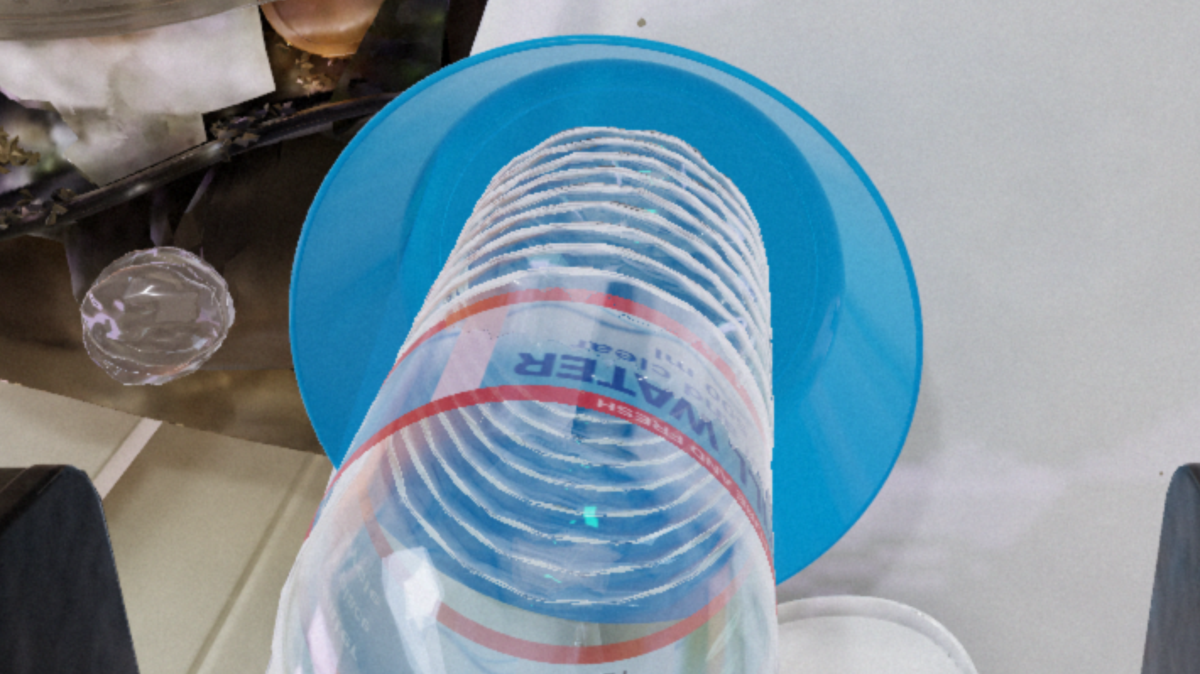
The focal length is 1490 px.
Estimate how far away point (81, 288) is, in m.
0.50
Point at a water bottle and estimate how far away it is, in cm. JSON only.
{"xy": [506, 462], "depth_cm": 17.1}
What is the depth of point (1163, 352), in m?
0.33
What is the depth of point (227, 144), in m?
0.48
